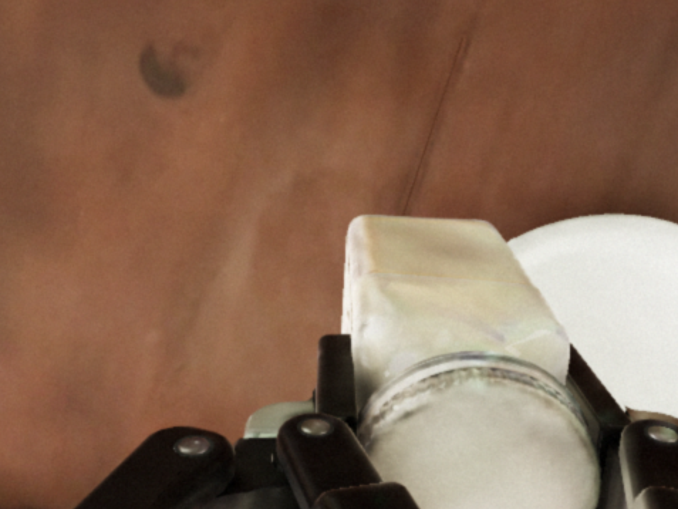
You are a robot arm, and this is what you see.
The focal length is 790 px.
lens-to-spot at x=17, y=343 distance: 30.7 cm.
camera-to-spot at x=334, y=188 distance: 28.9 cm.
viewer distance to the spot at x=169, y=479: 10.9 cm.
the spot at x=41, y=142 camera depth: 28.2 cm.
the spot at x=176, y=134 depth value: 28.2 cm.
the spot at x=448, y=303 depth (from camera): 15.7 cm.
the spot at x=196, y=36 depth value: 27.1 cm.
